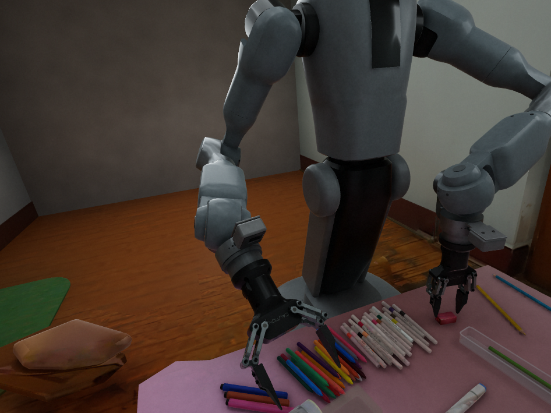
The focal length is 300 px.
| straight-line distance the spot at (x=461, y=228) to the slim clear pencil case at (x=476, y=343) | 241 mm |
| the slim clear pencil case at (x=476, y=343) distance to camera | 595 mm |
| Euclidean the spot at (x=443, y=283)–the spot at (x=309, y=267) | 464 mm |
